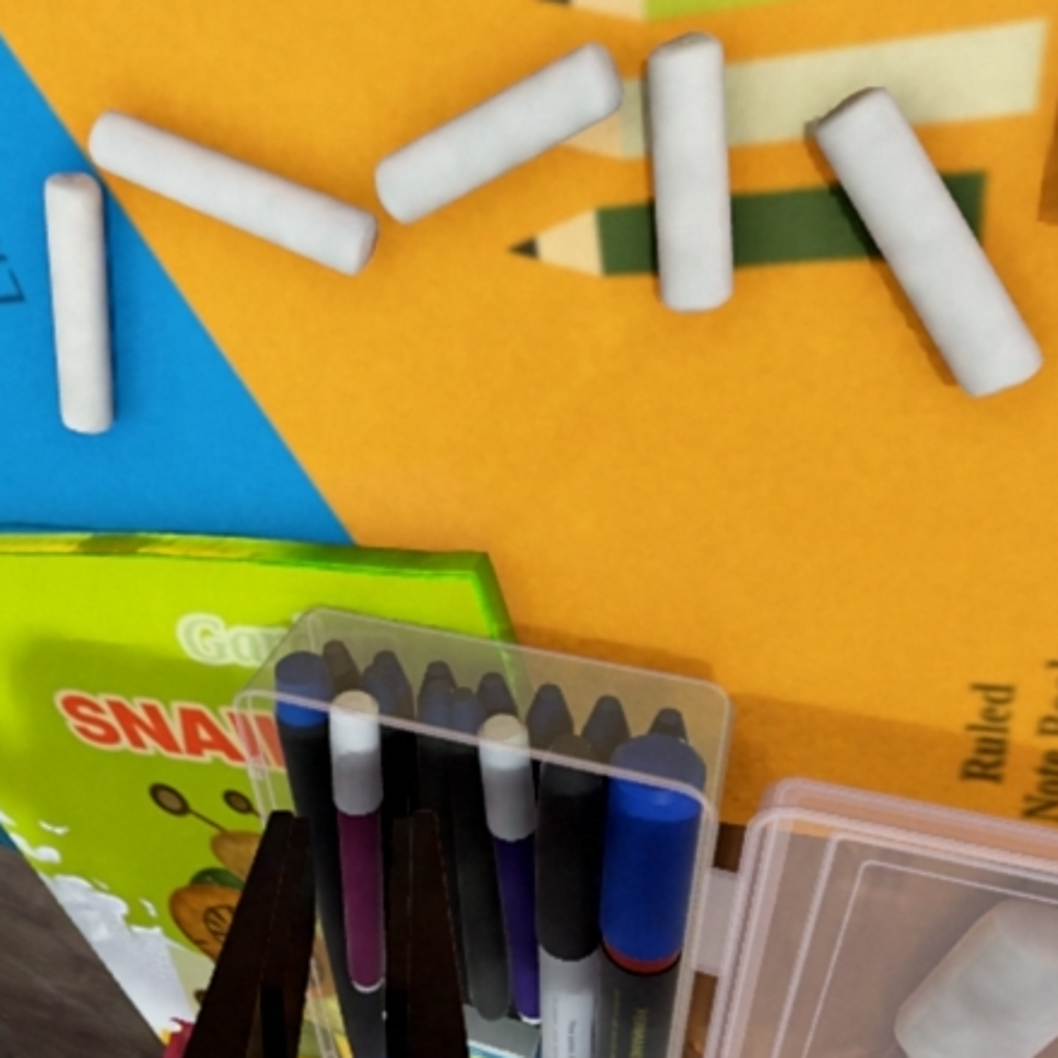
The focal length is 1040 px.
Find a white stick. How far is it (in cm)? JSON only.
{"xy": [304, 232], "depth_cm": 14.7}
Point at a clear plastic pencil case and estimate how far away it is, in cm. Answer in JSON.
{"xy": [917, 929], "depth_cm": 16.4}
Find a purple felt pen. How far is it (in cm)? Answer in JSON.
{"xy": [362, 835], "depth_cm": 19.2}
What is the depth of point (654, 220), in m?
0.137
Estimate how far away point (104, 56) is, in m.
0.152
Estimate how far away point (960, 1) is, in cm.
11.1
